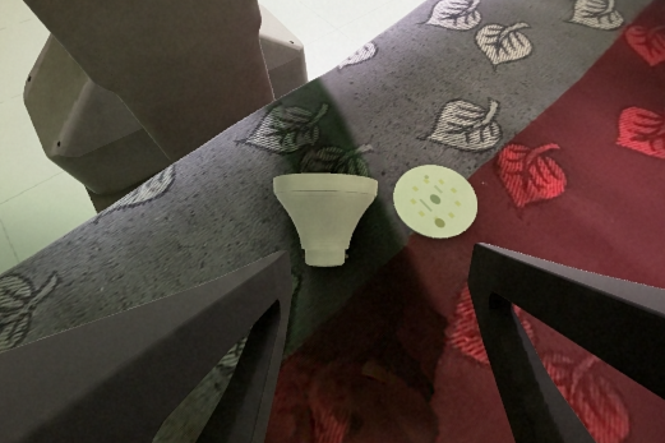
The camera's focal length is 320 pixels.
### Relative to the hand, does the pale green disc located at (430, 215) fall on the left or right?
Right.

### How far sideways must you move the gripper to be aligned with pixel (595, 83) (inches)?
Right by 7.7 inches.

### Determine whether pixel (595, 429) is positioned to the right of the gripper in the frame.
Yes.

### For pointing straight at pixel (595, 429), is the needed shift up or down in the camera frame?
Down.

### how far up or down should you move the gripper, in its own frame, to line up on pixel (595, 83) (inches)?
Up by 1.5 inches.

### Pixel (74, 259) closer than 5.7 inches to the fingertips?
No.

